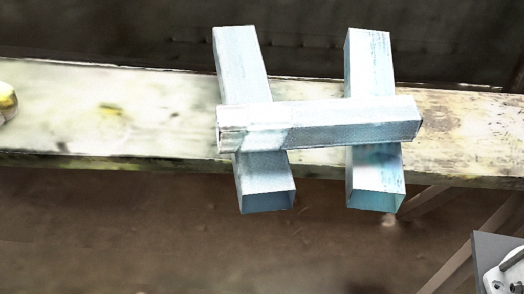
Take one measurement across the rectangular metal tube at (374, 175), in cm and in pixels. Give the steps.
Actual size ≈ 9.9 cm
Opposite edges: (374, 144), (376, 211)
Size in pixels = √((376 − 374)² + (211 − 144)²) = 67 px
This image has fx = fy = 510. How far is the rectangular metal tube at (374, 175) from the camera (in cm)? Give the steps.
Distance = focal length × actual size ÷ size in pixels = 510 × 9.9 ÷ 67 = 75.4 cm
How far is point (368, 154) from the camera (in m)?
0.754
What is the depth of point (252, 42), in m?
0.895
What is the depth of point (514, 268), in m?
0.660
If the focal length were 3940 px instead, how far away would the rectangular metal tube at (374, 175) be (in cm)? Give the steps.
Distance = focal length × actual size ÷ size in pixels = 3940 × 9.9 ÷ 67 = 582.2 cm
